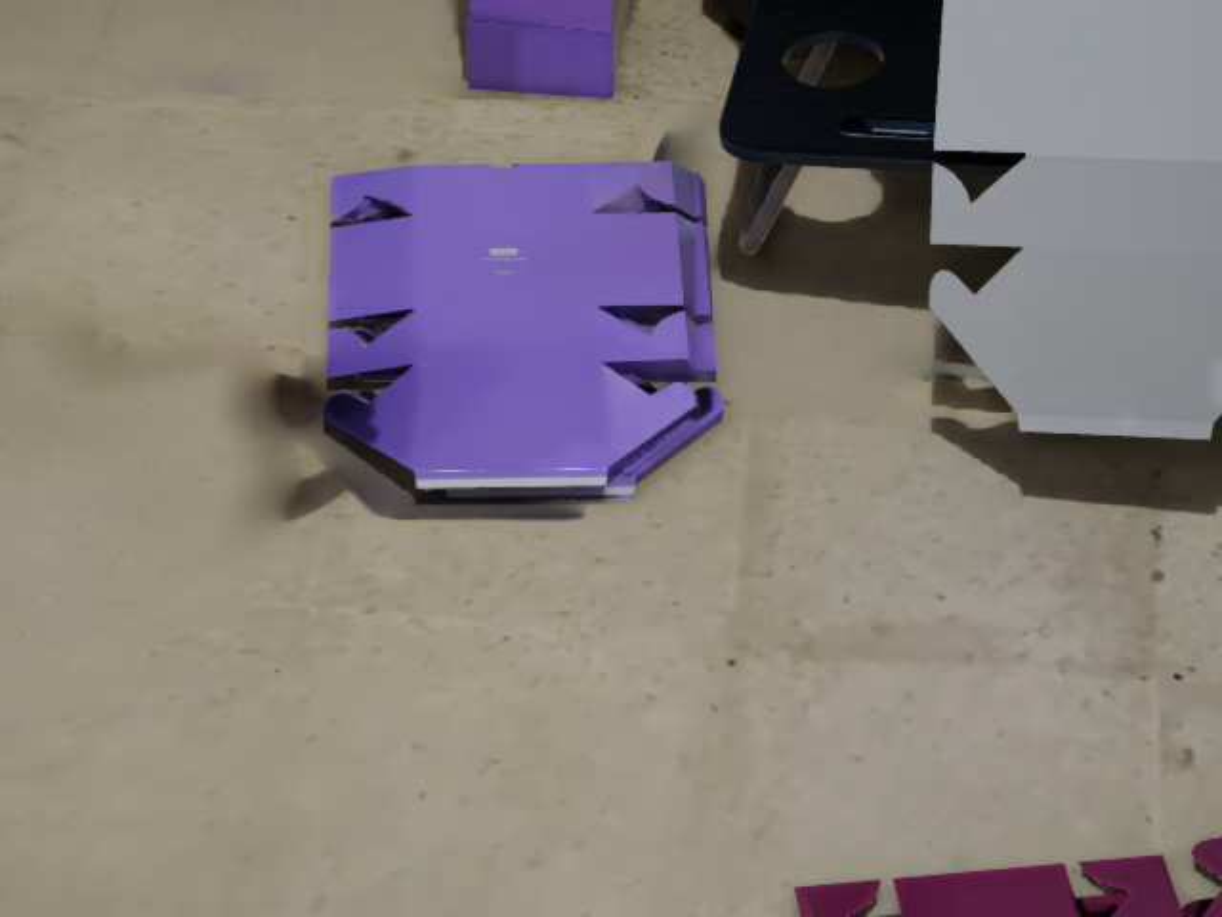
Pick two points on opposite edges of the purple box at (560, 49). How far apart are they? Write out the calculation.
True size: about 14.5 cm
Edge pixels: (468, 49), (620, 49)
Size in pixels = 620 - 468 = 152 px
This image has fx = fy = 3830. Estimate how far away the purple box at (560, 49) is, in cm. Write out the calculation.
Depth = focal length * true size / size in pixels = 3830 * 14.5 / 152 = 365.4 cm
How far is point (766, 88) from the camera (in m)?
3.330
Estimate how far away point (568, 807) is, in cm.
291.4
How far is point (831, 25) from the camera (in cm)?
339.9
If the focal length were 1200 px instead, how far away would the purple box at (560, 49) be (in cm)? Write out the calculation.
Depth = focal length * true size / size in pixels = 1200 * 14.5 / 152 = 114.5 cm
